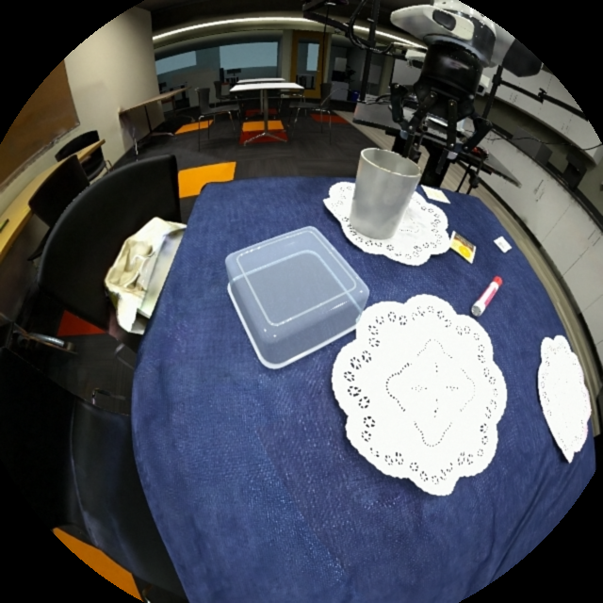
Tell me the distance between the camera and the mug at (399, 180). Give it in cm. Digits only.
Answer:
25.3
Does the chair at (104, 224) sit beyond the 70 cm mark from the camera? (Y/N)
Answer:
N
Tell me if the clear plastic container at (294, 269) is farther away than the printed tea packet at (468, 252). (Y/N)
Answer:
N
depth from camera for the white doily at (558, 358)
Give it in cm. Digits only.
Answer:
24.1
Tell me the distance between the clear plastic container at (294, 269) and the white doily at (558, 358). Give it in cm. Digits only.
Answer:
51.6
